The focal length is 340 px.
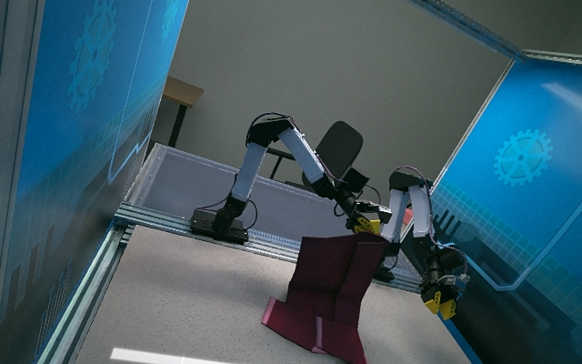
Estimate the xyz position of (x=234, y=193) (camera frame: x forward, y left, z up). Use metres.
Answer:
(1.083, 0.180, -0.036)

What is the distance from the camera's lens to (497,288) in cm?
118.7

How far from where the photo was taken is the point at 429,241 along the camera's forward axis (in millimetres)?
1156

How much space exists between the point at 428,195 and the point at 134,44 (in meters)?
1.00

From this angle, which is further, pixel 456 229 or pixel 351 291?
pixel 456 229

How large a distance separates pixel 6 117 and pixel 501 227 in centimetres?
141.1

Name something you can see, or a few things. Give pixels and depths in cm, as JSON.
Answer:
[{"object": "shirt", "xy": [317, 284], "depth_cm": 102.9}]

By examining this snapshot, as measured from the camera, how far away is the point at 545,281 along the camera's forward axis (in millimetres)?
1054

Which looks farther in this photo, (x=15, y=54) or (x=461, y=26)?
(x=461, y=26)

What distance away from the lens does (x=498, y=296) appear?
1.18 m

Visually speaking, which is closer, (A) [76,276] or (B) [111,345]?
(B) [111,345]

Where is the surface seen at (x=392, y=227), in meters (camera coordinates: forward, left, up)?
(1.272, -0.377, -0.167)

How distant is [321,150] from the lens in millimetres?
2598

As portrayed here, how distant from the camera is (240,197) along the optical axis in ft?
3.56

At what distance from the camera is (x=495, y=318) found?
1.16 m

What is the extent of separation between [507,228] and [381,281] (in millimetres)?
489

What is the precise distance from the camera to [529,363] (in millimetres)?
1026

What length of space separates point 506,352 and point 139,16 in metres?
1.35
